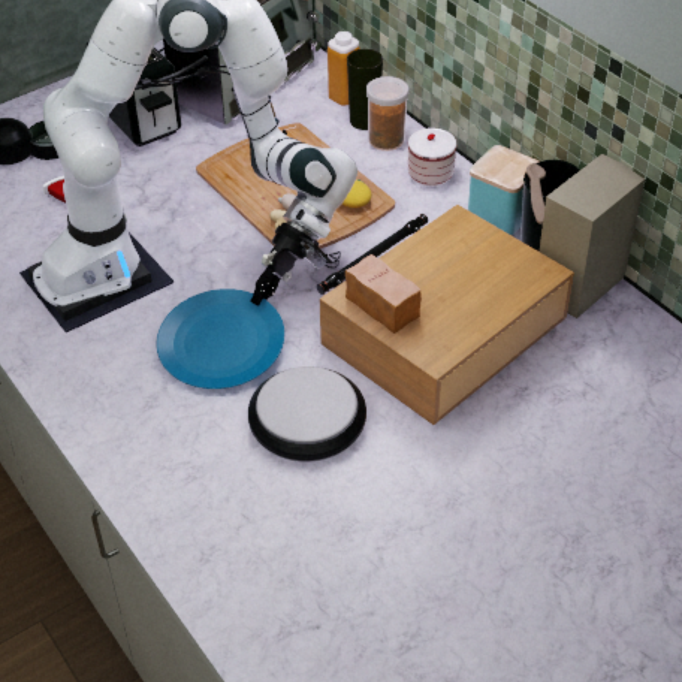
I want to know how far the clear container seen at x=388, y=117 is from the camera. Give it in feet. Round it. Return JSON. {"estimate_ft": 9}
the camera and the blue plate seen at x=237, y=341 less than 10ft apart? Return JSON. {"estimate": true}
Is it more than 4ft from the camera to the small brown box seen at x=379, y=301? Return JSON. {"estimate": true}
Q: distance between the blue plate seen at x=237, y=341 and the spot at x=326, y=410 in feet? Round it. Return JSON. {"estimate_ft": 1}
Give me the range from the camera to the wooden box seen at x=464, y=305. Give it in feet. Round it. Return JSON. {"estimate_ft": 8}
